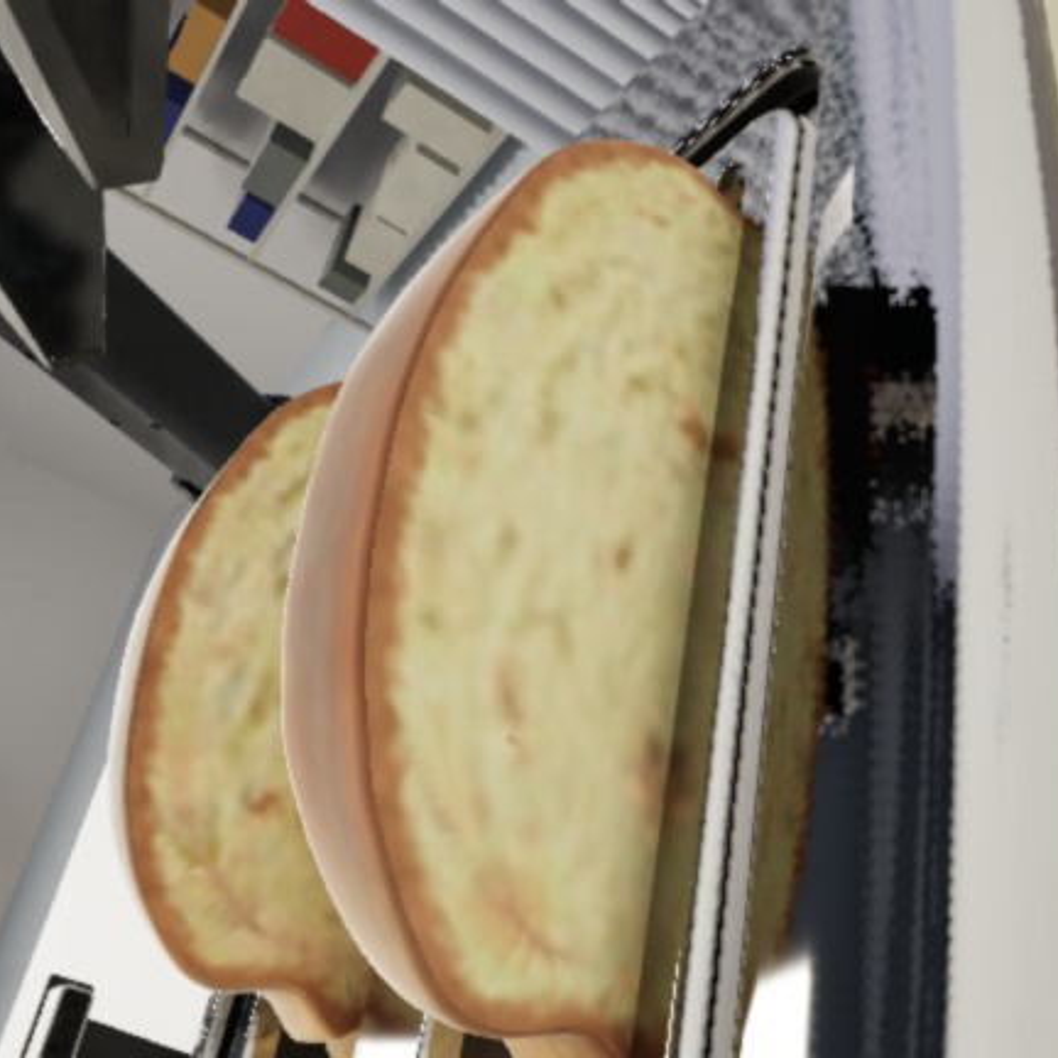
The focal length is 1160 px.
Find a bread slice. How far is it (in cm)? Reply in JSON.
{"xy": [520, 388], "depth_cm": 11.2}
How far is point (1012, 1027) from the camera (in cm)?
7.1
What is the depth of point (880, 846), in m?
0.082
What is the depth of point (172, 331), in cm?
55.6
